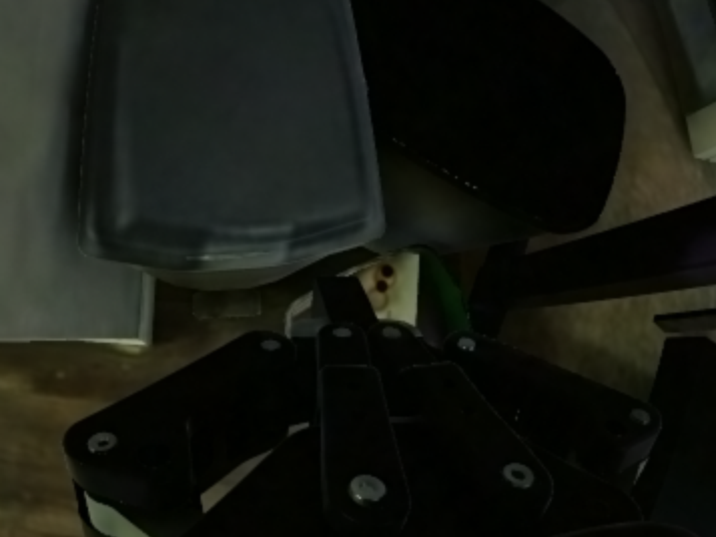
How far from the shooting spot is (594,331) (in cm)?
116.7

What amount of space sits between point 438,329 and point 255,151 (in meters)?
0.550

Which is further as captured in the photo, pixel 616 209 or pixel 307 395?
pixel 616 209

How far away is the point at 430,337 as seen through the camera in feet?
2.885

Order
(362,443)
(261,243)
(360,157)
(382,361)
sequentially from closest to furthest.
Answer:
(362,443) < (382,361) < (261,243) < (360,157)

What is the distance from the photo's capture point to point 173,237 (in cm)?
35.7

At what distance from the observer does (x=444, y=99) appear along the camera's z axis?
908 millimetres

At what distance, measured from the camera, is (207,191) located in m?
0.367

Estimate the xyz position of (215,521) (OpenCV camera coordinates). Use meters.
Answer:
(-0.020, 0.039, 0.071)

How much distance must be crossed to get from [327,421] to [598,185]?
0.636 meters

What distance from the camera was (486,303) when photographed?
0.902 metres

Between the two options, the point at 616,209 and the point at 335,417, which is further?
the point at 616,209

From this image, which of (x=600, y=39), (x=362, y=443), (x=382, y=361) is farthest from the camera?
(x=600, y=39)

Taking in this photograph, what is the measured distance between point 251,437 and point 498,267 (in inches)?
32.77

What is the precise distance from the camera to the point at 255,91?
386 mm

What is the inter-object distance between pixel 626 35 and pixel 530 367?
1637 mm

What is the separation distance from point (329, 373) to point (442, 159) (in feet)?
3.371

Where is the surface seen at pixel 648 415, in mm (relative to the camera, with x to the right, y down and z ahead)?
(67, 33, 103)

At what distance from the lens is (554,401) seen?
113mm

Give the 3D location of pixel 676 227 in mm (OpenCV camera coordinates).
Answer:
(351, -40, 499)

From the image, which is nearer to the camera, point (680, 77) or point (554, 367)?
point (554, 367)

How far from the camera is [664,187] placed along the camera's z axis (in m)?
1.297
